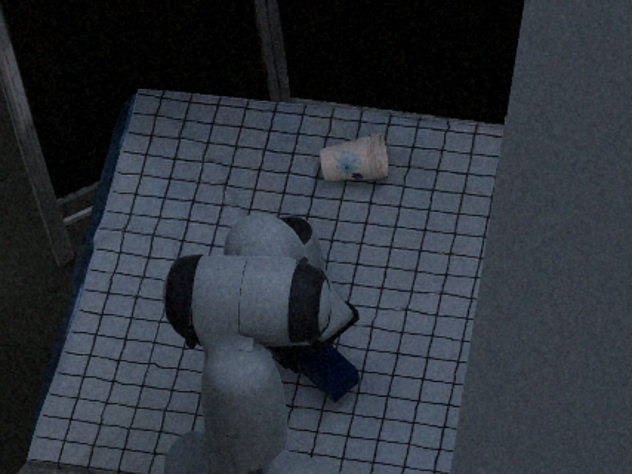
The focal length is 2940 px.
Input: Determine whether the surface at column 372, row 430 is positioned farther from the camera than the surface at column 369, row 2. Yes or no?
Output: No
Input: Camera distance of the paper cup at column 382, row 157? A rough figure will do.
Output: 4.7 meters
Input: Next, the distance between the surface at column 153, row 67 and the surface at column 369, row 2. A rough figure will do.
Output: 0.4 meters
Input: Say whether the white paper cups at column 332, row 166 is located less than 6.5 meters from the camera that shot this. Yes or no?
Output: Yes
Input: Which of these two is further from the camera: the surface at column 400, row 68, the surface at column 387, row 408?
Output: The surface at column 400, row 68
